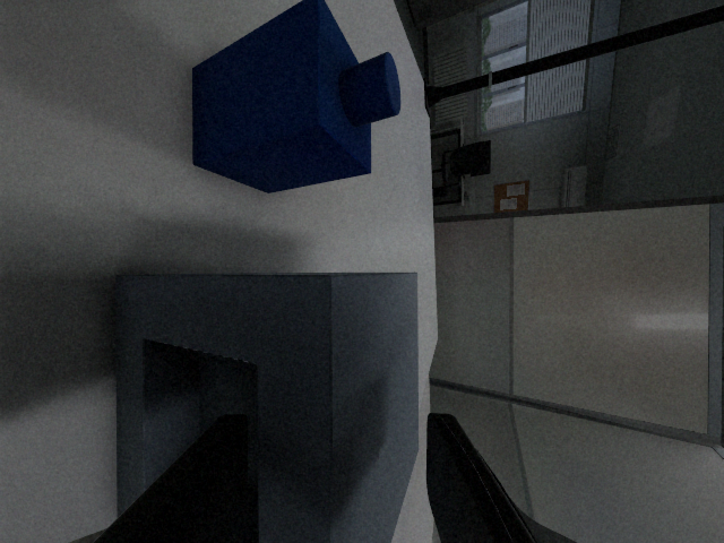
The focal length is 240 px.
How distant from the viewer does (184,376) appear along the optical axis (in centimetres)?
8.6

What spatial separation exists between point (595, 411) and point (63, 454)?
1692mm

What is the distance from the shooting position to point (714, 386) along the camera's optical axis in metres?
0.951

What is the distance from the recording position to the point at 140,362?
0.249 feet

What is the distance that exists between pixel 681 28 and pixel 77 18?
3.048 ft

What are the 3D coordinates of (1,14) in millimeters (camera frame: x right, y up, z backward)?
(-98, 70, -64)

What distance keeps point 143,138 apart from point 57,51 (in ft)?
0.086

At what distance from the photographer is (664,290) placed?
39.68 inches

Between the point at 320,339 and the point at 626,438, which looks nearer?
the point at 320,339

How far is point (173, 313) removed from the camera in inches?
2.67

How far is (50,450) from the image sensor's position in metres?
0.071

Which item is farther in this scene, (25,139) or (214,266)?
(214,266)

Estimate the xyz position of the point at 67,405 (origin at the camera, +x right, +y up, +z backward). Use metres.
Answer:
(-0.092, -0.042, -0.074)

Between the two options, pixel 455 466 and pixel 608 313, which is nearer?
pixel 455 466

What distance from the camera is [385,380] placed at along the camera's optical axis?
7.3 centimetres

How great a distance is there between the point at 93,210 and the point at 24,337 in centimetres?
4.1

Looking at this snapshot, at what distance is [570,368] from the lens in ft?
3.760
